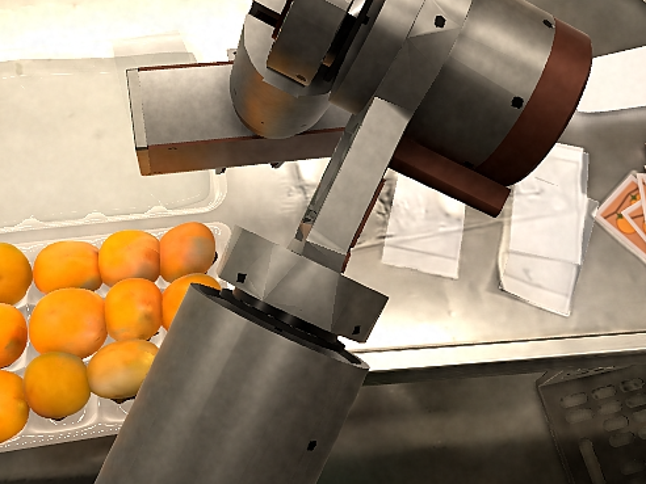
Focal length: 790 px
I need the actual distance from the spot at pixel (258, 333) to the spot at pixel (603, 399), not the on-screen one. Tell me briefly.
approx 134.7 centimetres
How far from the camera would you say the spot at pixel (607, 443) is? Tell me briefly.
Roughly 143.2 centimetres from the viewpoint.
What's the spatial distance between the label backing paper at pixel (634, 83) and the spot at pixel (286, 210)? Tell me briefly.
roughly 36.5 centimetres
Does the label backing paper at pixel (634, 83) fall at a range of less than 30 centimetres from the camera? Reply YES or NO.
NO
how far is it the backing papers at pixel (533, 217) to the spot at pixel (607, 443)
Tell me briefly.
Estimated: 89.4 centimetres.
What is the Euclidean distance between the spot at pixel (562, 189) and the spot at pixel (420, 198)? Tell me briefly.
Just about 13.1 centimetres.
